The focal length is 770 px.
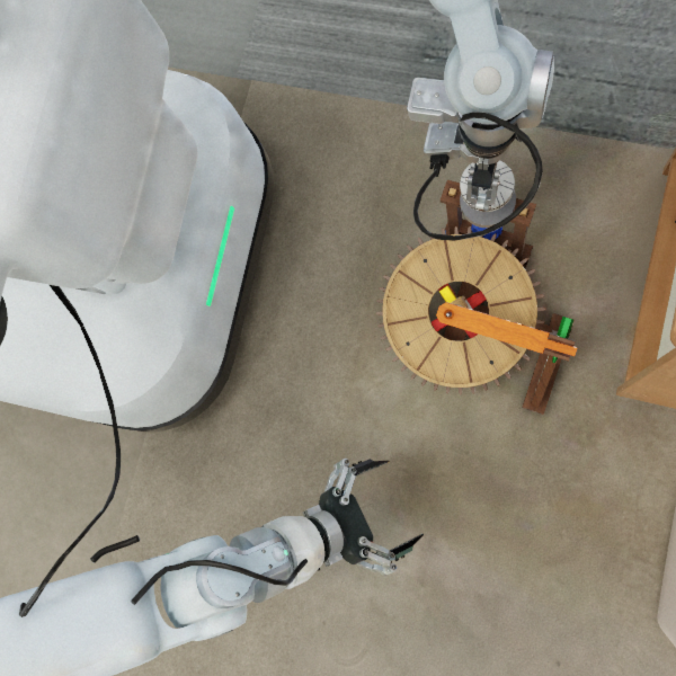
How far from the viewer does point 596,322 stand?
1280mm

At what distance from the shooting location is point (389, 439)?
130.6 centimetres

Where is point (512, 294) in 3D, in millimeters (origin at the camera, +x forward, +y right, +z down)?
(1201, 272, -68)

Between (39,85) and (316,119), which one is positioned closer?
(39,85)

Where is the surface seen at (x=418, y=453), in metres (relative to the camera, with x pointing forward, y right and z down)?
(1.293, 0.136, 0.195)

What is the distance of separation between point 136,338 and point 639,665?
0.91 m

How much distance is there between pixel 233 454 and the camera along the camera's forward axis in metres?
1.35

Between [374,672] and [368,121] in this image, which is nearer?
[374,672]

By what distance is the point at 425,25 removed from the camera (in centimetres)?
145.2

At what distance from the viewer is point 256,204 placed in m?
1.29

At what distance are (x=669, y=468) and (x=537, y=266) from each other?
1.278 ft

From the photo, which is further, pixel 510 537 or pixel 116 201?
pixel 510 537

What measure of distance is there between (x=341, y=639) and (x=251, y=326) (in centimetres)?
55.7

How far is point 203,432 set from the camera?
1368 mm

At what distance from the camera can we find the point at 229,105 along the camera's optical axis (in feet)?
4.01

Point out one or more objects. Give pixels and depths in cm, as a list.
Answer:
- orange wooden beam [483,320]: 109.7 cm

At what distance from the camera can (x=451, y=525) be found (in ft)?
4.14

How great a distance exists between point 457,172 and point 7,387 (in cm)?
83.2
